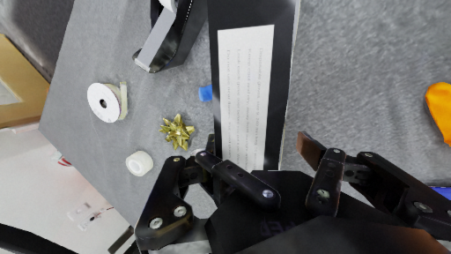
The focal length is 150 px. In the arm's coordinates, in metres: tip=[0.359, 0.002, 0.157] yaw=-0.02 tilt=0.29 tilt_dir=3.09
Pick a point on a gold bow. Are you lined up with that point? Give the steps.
Gold bow: pixel (181, 136)
Spot straight below the gripper: (260, 117)
Error right in the image ≈ -0.144 m
Error up in the image ≈ -0.045 m
Image right, in the arm's axes = (cos(yaw), sin(yaw)) = (cos(-0.02), sin(-0.02)) = (1.000, -0.020)
Image up, in the arm's axes = (-sin(yaw), cos(yaw)) = (0.020, 1.000)
Move = error right × image right + error up × image up = -0.144 × (1.000, -0.020) + (-0.045) × (0.020, 1.000) = (-0.145, -0.042) m
New position = tip + move = (0.359, 0.002) + (-0.145, -0.042) = (0.214, -0.040) m
Distance to move = √((-0.145)² + (-0.042)²) = 0.151 m
Lined up (within 0.02 m)? 0.151 ≥ 0.02, so no
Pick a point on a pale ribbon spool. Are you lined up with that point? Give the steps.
Pale ribbon spool: pixel (100, 101)
Spot straight below the gripper: (260, 117)
Error right in the image ≈ -0.329 m
Error up in the image ≈ 0.013 m
Image right, in the arm's axes = (cos(yaw), sin(yaw)) = (cos(-0.02), sin(-0.02)) = (1.000, -0.020)
Image up, in the arm's axes = (-sin(yaw), cos(yaw)) = (0.020, 1.000)
Move = error right × image right + error up × image up = -0.329 × (1.000, -0.020) + 0.013 × (0.020, 1.000) = (-0.329, 0.020) m
New position = tip + move = (0.359, 0.002) + (-0.329, 0.020) = (0.030, 0.022) m
Distance to move = √((-0.329)² + 0.020²) = 0.330 m
Lined up (within 0.02 m)? 0.330 ≥ 0.02, so no
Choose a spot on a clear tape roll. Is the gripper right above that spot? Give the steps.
Clear tape roll: pixel (144, 162)
Spot straight below the gripper: (260, 117)
Error right in the image ≈ -0.246 m
Error up in the image ≈ -0.120 m
Image right, in the arm's axes = (cos(yaw), sin(yaw)) = (cos(-0.02), sin(-0.02)) = (1.000, -0.020)
Image up, in the arm's axes = (-sin(yaw), cos(yaw)) = (0.020, 1.000)
Move = error right × image right + error up × image up = -0.246 × (1.000, -0.020) + (-0.120) × (0.020, 1.000) = (-0.248, -0.115) m
New position = tip + move = (0.359, 0.002) + (-0.248, -0.115) = (0.111, -0.113) m
Distance to move = √((-0.248)² + (-0.115)²) = 0.273 m
Lined up (within 0.02 m)? 0.273 ≥ 0.02, so no
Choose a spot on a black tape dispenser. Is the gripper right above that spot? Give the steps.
Black tape dispenser: pixel (174, 49)
Spot straight below the gripper: (260, 117)
Error right in the image ≈ -0.118 m
Error up in the image ≈ 0.098 m
Image right, in the arm's axes = (cos(yaw), sin(yaw)) = (cos(-0.02), sin(-0.02)) = (1.000, -0.020)
Image up, in the arm's axes = (-sin(yaw), cos(yaw)) = (0.020, 1.000)
Move = error right × image right + error up × image up = -0.118 × (1.000, -0.020) + 0.098 × (0.020, 1.000) = (-0.116, 0.100) m
New position = tip + move = (0.359, 0.002) + (-0.116, 0.100) = (0.243, 0.102) m
Distance to move = √((-0.116)² + 0.100²) = 0.153 m
Lined up (within 0.02 m)? 0.153 ≥ 0.02, so no
